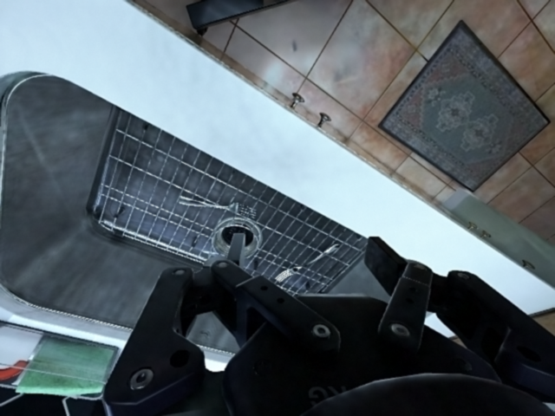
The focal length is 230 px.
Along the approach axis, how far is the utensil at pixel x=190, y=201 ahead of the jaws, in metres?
0.368
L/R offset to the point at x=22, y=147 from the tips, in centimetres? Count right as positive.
-33.2
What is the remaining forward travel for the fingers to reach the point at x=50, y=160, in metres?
0.219
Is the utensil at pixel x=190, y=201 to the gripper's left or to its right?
left
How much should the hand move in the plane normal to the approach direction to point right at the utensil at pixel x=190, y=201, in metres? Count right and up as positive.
-0.198, -0.078
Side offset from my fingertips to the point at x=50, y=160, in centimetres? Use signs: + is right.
-34.8
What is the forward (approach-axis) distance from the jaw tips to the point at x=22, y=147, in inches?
6.6
